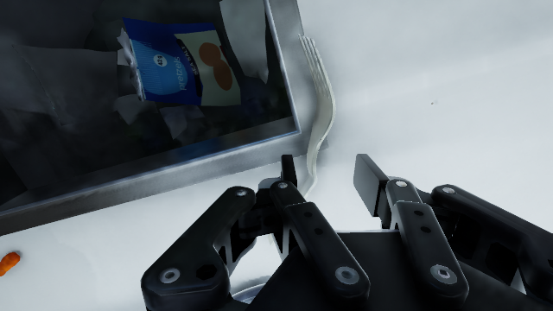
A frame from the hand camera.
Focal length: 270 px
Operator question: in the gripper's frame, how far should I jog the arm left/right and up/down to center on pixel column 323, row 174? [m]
0.006 m to the right, 0.016 m down.
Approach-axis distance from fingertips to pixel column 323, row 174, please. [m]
Approximately 0.023 m.
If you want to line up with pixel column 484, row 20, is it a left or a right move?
Right.
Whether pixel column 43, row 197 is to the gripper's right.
Nope.
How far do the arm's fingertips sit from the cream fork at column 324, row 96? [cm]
Approximately 4.4 cm.
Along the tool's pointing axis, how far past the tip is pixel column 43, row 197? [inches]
Approximately 1.2 in.
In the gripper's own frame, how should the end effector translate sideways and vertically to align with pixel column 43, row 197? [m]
0.209 m to the left, 0.038 m down.
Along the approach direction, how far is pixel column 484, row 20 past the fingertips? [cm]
Approximately 2.5 cm.
